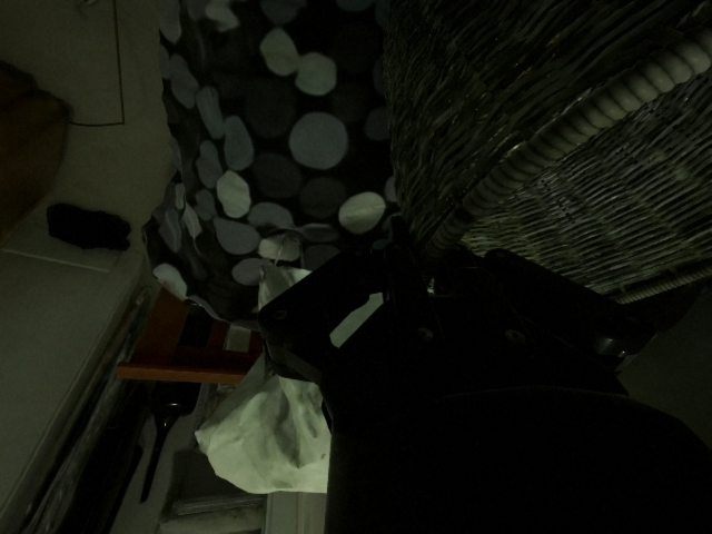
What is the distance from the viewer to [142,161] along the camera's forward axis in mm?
1129

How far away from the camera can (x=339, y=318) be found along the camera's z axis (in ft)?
0.383

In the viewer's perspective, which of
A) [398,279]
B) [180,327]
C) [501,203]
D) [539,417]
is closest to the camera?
[539,417]

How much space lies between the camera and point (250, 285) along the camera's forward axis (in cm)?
62.2

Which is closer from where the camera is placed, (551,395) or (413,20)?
(551,395)

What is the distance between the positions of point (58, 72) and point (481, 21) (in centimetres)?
139.4

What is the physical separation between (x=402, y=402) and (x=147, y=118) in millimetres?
1375

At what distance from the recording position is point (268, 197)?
448 millimetres

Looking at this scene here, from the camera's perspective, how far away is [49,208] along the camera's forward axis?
1206 millimetres

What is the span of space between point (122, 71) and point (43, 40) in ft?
0.641

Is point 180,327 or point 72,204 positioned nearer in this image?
point 180,327

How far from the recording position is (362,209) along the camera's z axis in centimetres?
49.7

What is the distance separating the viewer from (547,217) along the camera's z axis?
0.952ft

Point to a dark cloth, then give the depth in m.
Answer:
[104,228], 1.299 m

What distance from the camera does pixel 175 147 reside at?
0.574m

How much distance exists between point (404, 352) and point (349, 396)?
0.76 inches

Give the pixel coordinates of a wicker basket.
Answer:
(470, 51)

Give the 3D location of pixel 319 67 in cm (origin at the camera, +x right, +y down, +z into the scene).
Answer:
(-4.5, -24.6, 32.8)

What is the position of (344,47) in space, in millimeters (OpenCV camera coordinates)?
(-14, -255, 309)
